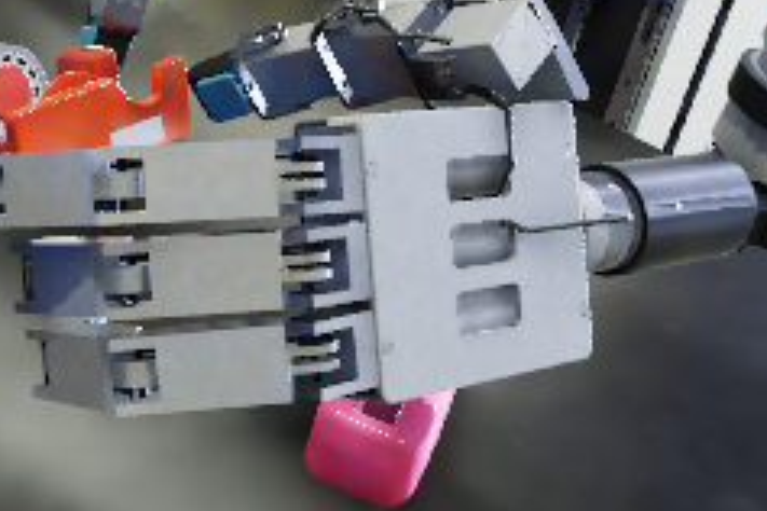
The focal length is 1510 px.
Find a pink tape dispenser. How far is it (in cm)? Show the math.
Pixel: (389, 457)
Edges: (317, 407), (430, 453)
Size in pixels = √((430 - 317)² + (453 - 407)²) = 122 px
True size ≈ 5.6 cm
Depth = focal length × true size / size in pixels = 1510 × 5.6 / 122 = 69.3 cm
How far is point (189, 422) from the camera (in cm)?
73.2
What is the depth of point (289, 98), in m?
0.638
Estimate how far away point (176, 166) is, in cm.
50.9
